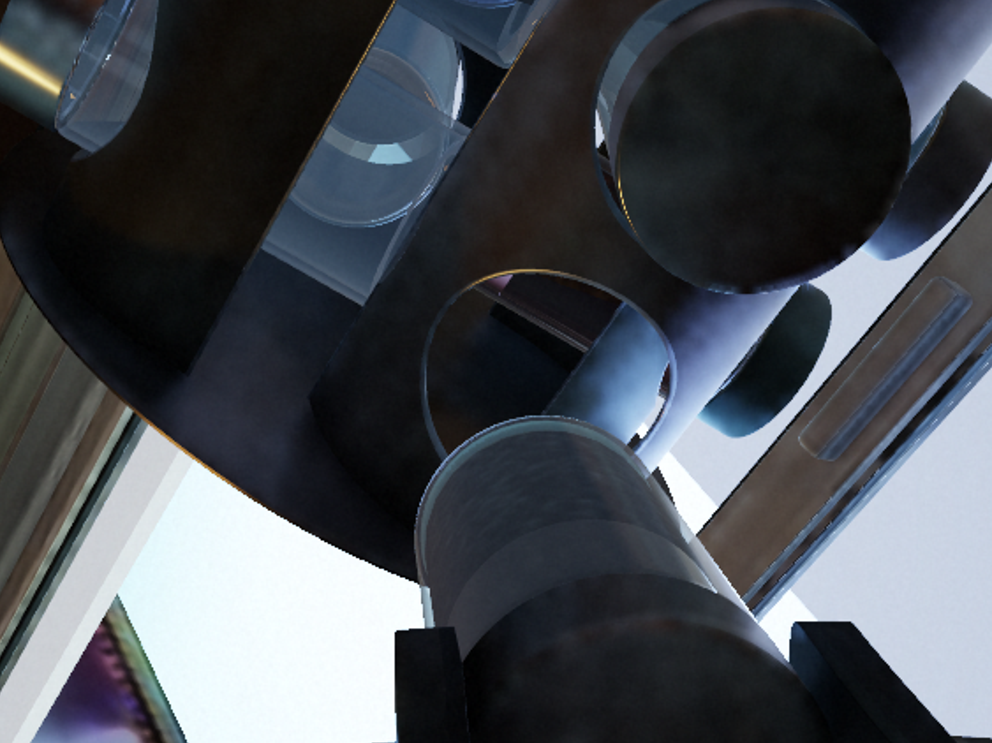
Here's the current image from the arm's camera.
Q: Give the lateral move that would center the gripper on the spice jar @ (753, 78). In mm, please. Tell me briefly.
A: That's 26 mm to the right.
Q: How much up or down, in tool terms, separates the jaws' aim from the spice jar @ (753, 78) in mm? Tell me briefly.
A: It's 73 mm up.
Q: Does the TCP fall short of the spice jar @ (753, 78) after 100 mm along its heading? Reply YES or NO.
A: NO.
